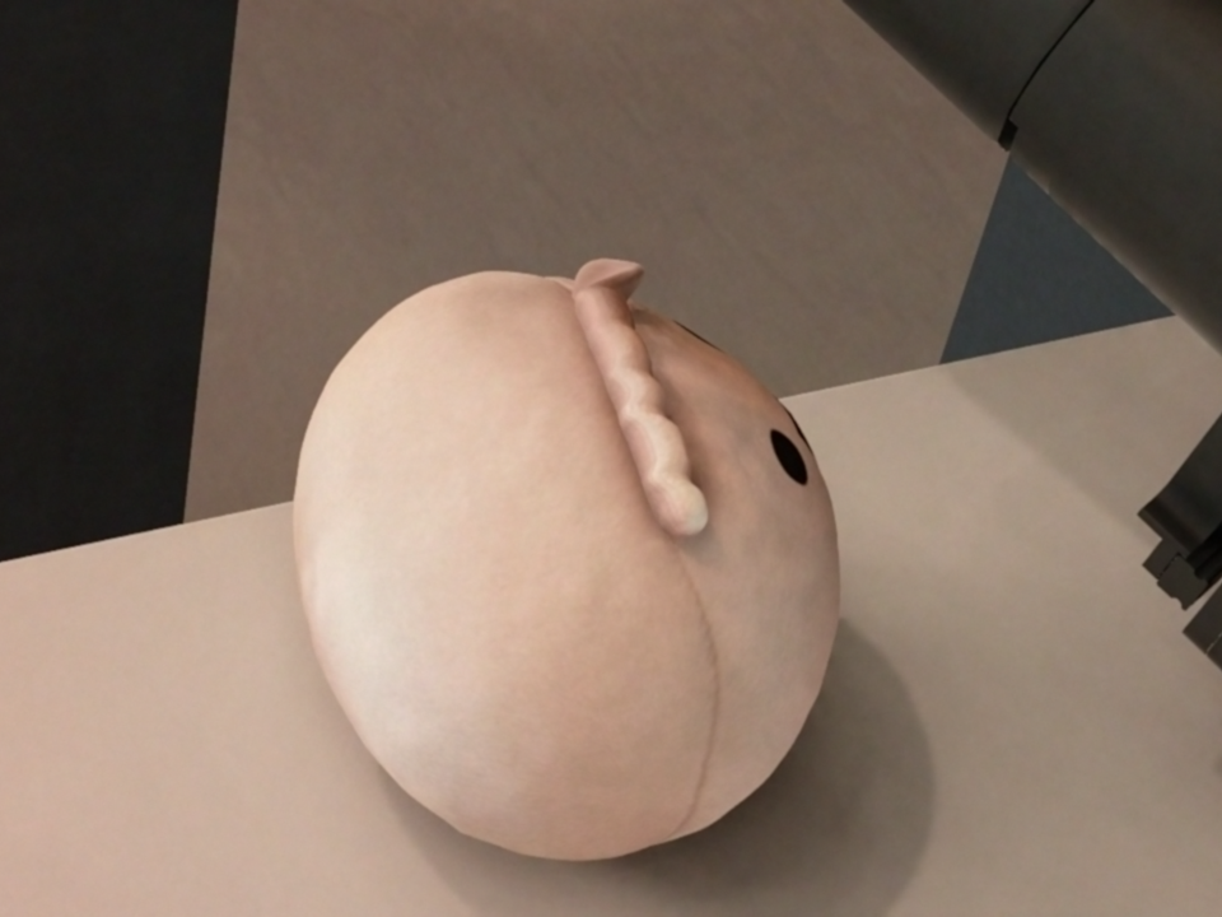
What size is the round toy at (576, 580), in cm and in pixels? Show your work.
True size ~ 8.9 cm
Edges: (348, 352), (770, 774)
Size in the image = sqrt((770 - 348)**2 + (774 - 352)**2) = 597 px
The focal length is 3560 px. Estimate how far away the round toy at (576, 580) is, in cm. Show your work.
Depth = focal length * true size / size in the image = 3560 * 8.9 / 597 = 53.1 cm
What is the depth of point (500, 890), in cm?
55.3
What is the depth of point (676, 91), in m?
1.799
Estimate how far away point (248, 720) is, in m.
0.565
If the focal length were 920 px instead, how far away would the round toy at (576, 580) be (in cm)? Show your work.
Depth = focal length * true size / size in the image = 920 * 8.9 / 597 = 13.7 cm
